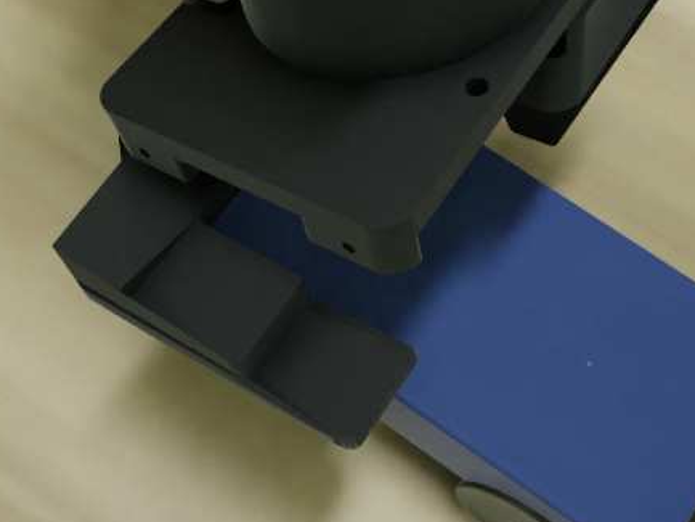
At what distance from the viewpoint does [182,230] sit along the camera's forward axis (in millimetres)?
170

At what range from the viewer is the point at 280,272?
0.162 meters

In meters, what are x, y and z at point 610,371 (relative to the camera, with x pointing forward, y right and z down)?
(0.229, 0.064, 0.027)

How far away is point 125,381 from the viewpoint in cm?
25.6

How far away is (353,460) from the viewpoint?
25.7cm

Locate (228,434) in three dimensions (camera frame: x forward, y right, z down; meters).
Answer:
(0.254, -0.033, 0.048)

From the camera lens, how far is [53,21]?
0.972ft

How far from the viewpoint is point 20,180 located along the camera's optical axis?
27.4 cm

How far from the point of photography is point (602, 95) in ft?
1.036

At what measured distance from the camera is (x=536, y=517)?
0.735ft

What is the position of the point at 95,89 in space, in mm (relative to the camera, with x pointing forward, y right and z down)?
(289, -80, -54)

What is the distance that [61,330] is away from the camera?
259mm
